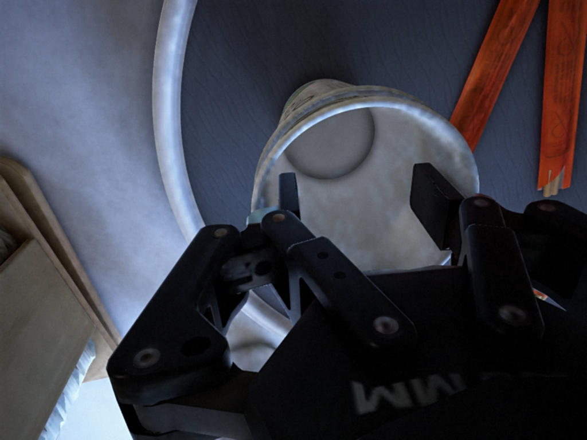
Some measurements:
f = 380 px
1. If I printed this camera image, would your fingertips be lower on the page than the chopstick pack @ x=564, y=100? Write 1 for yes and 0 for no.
1
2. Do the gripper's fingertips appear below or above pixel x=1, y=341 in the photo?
above
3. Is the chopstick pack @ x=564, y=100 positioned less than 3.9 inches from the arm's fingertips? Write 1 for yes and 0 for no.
0
